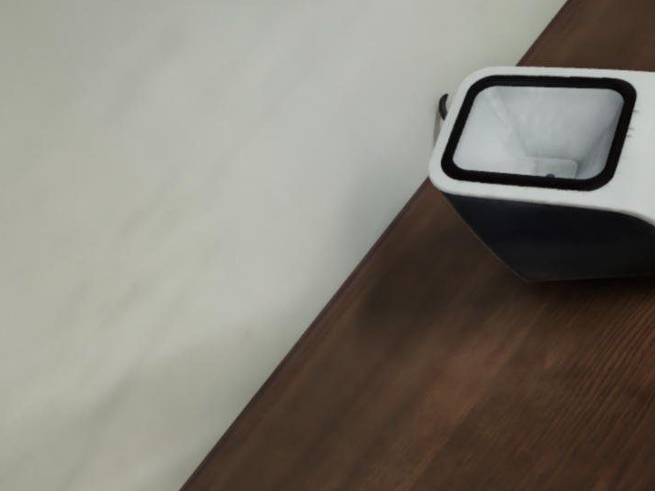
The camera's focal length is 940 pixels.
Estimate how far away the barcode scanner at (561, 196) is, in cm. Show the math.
Physical size ≈ 10.7 cm
Endpoints: (561, 68), (561, 279)
Size in pixels = 279 − 68 = 211 px
Distance = focal length × physical size / size in pixels = 940 × 10.7 / 211 = 47.7 cm
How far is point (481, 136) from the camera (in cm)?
48.9
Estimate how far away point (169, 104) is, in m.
0.514
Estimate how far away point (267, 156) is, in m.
0.555
